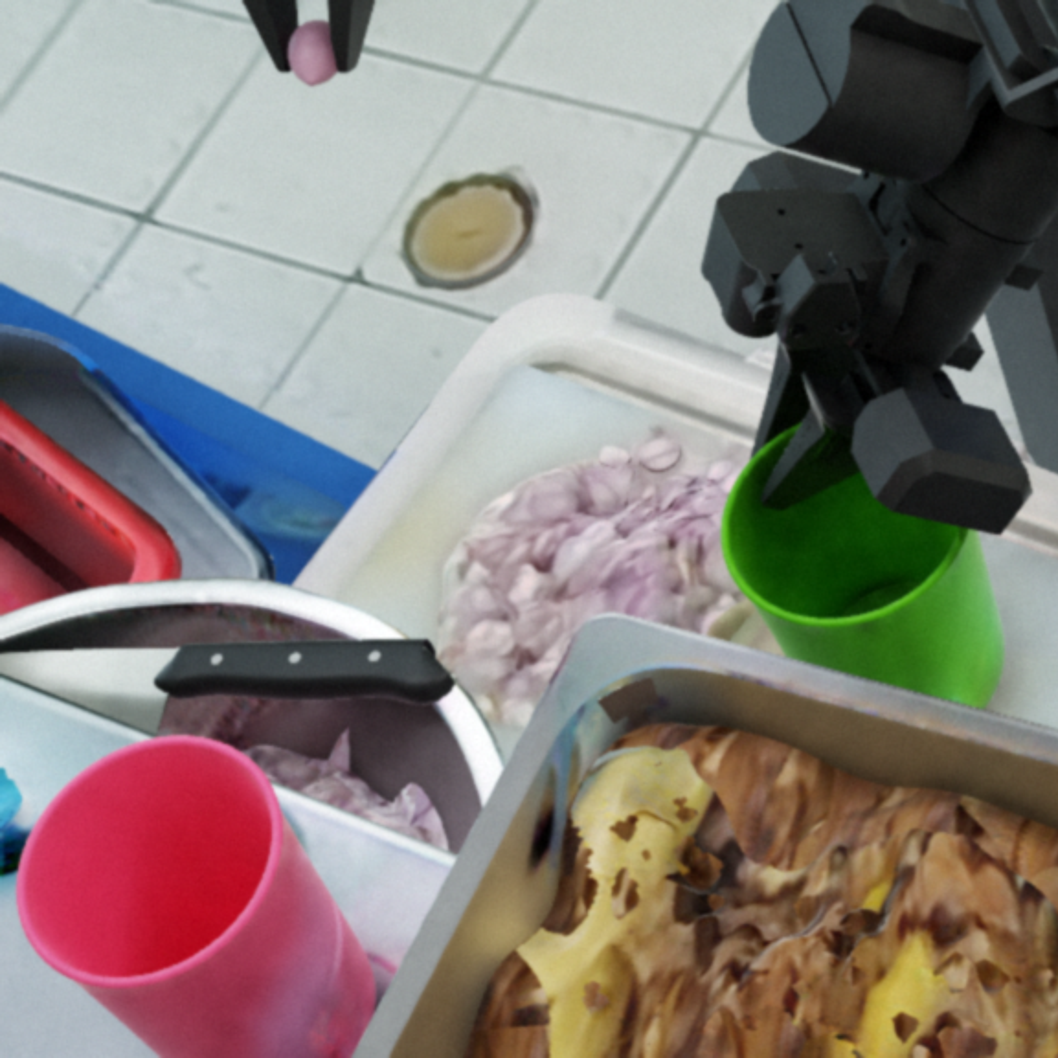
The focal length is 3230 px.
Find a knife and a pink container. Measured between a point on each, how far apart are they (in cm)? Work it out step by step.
Knife: at (215, 669), depth ≈ 126.5 cm
Pink container: at (175, 895), depth ≈ 108.8 cm
Gap across the image ≈ 7.0 cm
Depth gap = 126.5 − 108.8 = 17.7 cm
Straight-line distance = √(gap across the image² + depth gap²) = √(7.0² + 17.7²) = 19.0 cm
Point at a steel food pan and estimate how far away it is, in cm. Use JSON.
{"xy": [441, 983], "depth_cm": 97.6}
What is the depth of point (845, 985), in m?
0.957
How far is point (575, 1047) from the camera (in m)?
0.979
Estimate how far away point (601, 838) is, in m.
1.008
